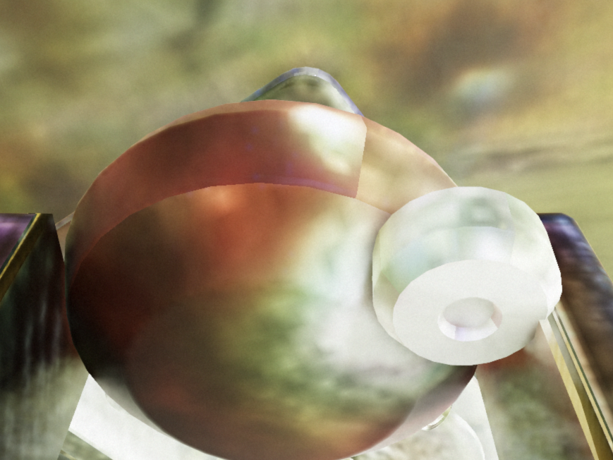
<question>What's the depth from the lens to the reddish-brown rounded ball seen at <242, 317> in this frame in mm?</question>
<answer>61</answer>
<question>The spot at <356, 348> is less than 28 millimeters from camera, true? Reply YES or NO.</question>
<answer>NO</answer>
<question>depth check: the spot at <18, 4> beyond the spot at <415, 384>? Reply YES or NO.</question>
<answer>YES</answer>
